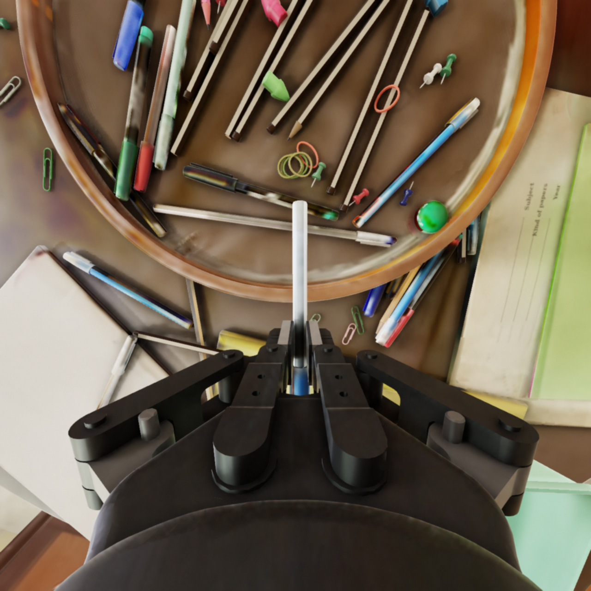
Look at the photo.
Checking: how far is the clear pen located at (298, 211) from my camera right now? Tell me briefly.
Approximately 5.7 inches.
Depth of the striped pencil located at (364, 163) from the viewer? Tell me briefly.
Close to 9.1 inches.
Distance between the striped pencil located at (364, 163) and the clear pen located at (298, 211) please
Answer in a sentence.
It comes to 5.0 inches.
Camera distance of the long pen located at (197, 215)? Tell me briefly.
9.3 inches or so.
